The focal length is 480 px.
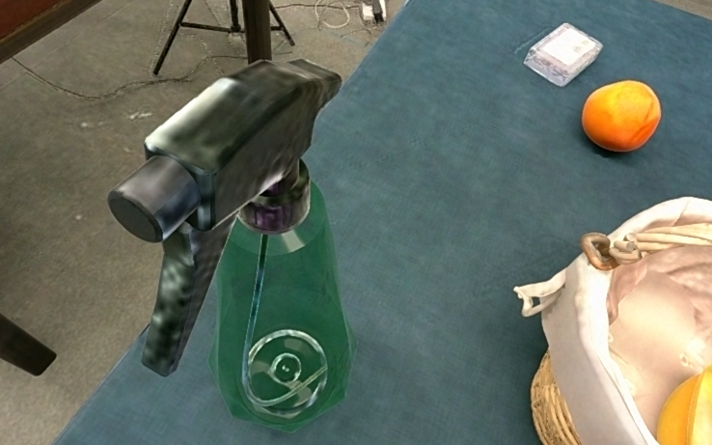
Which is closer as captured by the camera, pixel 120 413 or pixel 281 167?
pixel 281 167

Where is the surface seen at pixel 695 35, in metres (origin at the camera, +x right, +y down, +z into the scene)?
(0.488, -0.270, 0.679)

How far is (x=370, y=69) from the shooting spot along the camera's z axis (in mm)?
567

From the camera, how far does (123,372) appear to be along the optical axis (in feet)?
1.194

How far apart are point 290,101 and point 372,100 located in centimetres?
42.9

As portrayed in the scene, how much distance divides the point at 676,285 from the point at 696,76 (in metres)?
0.388

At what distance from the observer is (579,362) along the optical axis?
0.284m

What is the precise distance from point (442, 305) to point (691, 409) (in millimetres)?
183

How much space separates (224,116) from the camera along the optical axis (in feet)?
0.372

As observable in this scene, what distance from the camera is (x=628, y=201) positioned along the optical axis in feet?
1.650

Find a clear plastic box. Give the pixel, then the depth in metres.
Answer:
[549, 54], 0.582 metres

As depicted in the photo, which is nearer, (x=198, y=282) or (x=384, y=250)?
(x=198, y=282)

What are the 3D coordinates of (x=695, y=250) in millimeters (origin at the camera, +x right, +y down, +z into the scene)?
(260, 21, 370)

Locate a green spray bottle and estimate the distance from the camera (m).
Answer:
(304,357), 0.242 m

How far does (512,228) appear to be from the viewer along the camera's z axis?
46.9 centimetres

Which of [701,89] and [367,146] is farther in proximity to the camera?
[701,89]

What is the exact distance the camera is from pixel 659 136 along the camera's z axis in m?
0.560

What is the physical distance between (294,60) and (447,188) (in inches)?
13.79

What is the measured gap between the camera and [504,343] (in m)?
0.407

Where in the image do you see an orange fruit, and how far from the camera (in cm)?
(632, 107), 48.2 cm
